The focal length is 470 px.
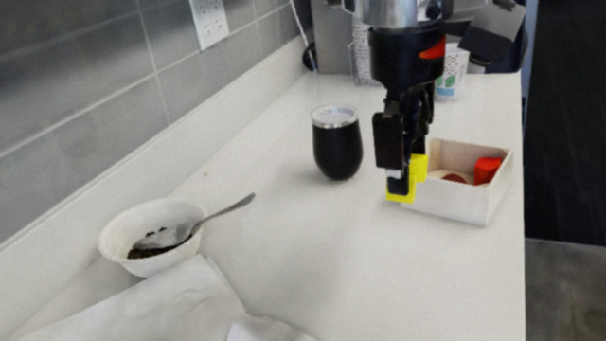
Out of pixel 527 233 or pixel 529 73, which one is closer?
pixel 529 73

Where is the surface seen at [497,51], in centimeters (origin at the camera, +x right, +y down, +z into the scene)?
(15.5, -9.5, 37.7)

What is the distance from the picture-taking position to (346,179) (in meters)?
0.831

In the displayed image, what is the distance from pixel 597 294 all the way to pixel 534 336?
32.2 centimetres

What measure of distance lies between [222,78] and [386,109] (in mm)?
656

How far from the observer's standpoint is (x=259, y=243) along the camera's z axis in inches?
27.61

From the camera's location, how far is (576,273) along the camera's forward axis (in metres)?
1.742

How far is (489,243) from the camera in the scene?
636 millimetres

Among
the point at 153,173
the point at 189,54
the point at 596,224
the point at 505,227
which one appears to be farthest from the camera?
the point at 596,224

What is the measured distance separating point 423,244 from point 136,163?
475mm

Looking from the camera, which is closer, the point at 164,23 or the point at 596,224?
the point at 164,23

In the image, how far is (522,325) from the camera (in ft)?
1.681

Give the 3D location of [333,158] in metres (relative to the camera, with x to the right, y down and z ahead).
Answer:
(0.052, -0.020, 0.794)

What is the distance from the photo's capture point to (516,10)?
44.6 centimetres

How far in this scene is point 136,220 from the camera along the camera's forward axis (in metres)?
0.724

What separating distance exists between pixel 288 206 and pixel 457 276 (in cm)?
29.7

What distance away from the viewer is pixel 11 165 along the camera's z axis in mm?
599
